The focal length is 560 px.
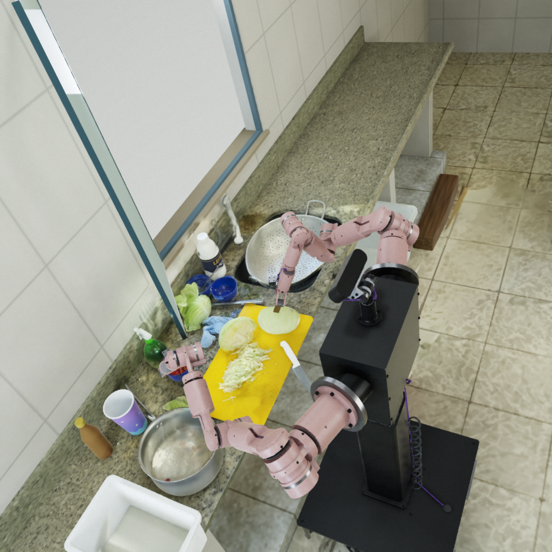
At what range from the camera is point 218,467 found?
1.726 m

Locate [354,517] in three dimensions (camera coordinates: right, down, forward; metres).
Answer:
(0.298, 0.918, 2.137)

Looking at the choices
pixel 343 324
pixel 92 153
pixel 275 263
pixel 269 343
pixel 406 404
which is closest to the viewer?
pixel 92 153

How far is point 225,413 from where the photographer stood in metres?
1.885

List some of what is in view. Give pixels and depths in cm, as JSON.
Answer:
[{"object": "purple cup", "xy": [121, 411], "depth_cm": 189.7}, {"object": "pale green cabbage wedge", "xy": [229, 333], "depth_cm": 202.6}, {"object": "blue bowl", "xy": [227, 290], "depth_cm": 228.9}]

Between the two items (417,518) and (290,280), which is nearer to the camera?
(290,280)

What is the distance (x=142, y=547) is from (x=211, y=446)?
396 mm

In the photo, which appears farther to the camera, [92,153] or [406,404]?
[406,404]

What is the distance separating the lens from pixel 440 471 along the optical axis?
219.3 centimetres

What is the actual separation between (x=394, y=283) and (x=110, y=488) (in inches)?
40.00

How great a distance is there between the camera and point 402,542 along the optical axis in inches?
80.45

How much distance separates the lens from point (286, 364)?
197.7 centimetres

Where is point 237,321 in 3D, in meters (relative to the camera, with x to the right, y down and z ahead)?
(-0.139, 0.163, 2.028)

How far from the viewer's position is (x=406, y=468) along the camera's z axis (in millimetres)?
2065

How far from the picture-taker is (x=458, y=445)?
2249mm

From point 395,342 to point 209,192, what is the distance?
125.3 cm

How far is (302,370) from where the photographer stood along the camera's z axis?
194.0 cm

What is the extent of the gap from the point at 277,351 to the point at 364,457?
0.478 m
